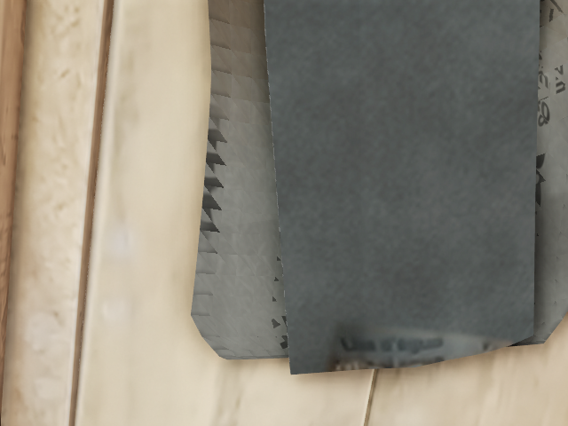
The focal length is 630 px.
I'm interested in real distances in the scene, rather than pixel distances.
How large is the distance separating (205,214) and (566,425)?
0.468 ft

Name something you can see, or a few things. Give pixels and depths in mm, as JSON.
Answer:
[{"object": "dark grey sheet", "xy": [390, 144], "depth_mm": 189}]

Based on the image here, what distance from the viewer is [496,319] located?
198mm

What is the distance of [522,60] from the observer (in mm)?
179

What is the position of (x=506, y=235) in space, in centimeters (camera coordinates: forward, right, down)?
(19.2, 6.7, 0.7)

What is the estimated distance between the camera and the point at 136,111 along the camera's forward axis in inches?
7.73

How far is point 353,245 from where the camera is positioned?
19.7 cm

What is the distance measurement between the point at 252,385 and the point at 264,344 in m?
0.017

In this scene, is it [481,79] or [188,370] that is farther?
[188,370]

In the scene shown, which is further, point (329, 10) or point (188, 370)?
point (188, 370)

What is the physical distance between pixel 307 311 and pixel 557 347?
8.5 cm

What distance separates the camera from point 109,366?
0.213 metres

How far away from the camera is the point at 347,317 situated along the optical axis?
20.2 cm

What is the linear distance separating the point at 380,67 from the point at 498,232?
0.202ft

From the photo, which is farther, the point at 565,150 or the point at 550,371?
the point at 550,371

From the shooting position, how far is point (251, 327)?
8.15 inches

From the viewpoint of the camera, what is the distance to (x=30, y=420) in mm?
217

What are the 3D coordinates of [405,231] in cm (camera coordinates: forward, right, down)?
(19.4, 3.7, 0.6)
